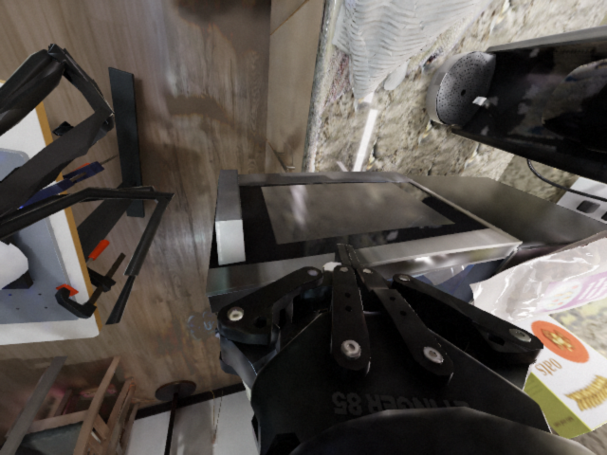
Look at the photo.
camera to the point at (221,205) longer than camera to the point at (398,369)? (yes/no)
Yes

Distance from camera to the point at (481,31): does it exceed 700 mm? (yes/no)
No

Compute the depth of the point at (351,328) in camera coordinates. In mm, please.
75

